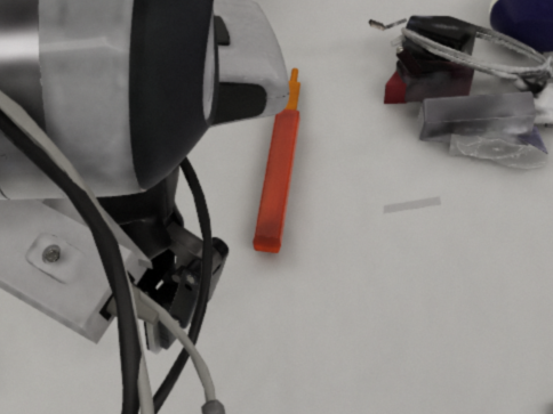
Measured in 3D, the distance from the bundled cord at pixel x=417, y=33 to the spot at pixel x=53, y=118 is 55 centimeters.
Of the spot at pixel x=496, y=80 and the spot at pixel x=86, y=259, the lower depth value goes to the spot at pixel x=86, y=259.
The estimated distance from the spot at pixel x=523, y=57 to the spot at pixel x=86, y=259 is 58 centimeters.
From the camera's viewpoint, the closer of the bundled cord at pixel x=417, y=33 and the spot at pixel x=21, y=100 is the spot at pixel x=21, y=100.
